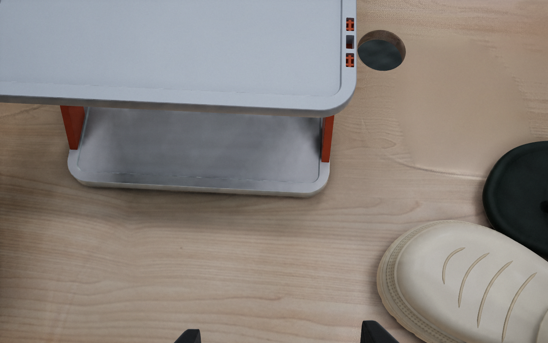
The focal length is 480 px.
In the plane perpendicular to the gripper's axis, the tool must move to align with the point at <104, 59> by 11 centimetres left and 2 centimetres up.
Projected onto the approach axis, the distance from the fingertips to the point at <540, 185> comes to 30 centimetres.
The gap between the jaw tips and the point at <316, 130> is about 36 centimetres.
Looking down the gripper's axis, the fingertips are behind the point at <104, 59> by 22 centimetres.
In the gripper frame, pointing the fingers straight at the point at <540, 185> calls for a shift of 24 centimetres right and 11 centimetres down.
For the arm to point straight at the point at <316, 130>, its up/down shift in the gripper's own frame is 7 centimetres down.
